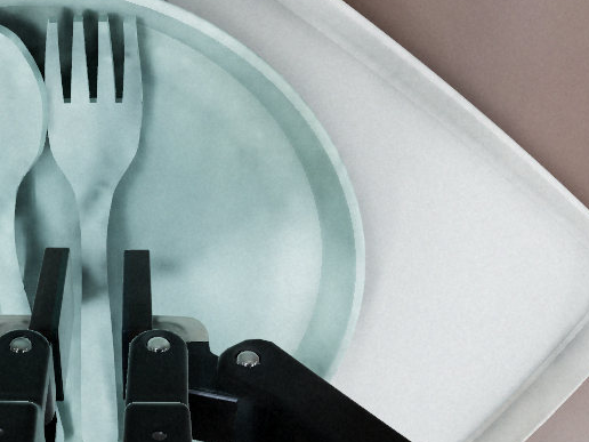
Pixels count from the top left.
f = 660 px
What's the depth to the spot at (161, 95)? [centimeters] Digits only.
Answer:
16.7
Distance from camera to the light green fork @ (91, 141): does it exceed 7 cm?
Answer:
yes
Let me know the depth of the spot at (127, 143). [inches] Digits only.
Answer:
6.6
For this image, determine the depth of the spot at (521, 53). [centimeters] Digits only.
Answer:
19.6
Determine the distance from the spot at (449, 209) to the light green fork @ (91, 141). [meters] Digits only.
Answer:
0.114
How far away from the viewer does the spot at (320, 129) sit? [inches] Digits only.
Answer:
6.3
